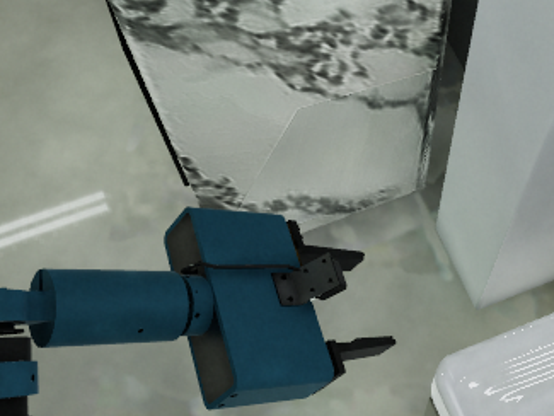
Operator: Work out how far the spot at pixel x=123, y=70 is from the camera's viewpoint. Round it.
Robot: 1.9 m, roughly.
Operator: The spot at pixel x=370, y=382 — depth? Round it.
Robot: I'd estimate 1.5 m.
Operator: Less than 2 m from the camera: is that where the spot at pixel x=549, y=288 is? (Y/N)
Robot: Y
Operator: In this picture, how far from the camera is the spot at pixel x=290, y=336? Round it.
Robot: Depth: 0.5 m.
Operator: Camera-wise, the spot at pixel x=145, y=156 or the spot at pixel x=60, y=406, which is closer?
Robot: Going with the spot at pixel x=60, y=406.
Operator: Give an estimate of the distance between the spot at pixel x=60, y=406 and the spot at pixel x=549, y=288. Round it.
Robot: 1.0 m
